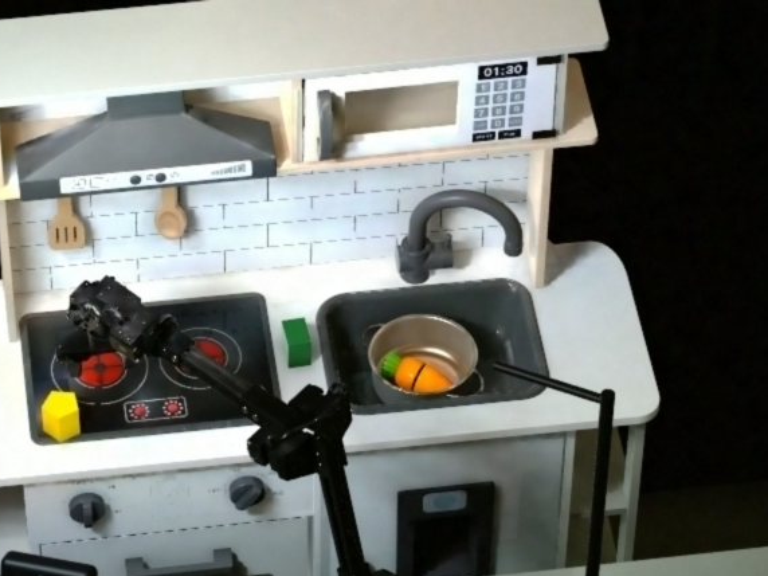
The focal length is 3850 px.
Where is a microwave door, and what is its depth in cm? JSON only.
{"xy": [474, 105], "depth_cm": 405.9}
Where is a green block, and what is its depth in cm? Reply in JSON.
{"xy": [296, 344], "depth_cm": 421.6}
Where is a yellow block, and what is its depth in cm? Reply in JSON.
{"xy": [61, 416], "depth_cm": 413.7}
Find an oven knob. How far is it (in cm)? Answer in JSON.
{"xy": [247, 492], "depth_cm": 419.7}
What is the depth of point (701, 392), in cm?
494.4
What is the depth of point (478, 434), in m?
4.183
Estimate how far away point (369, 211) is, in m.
4.297
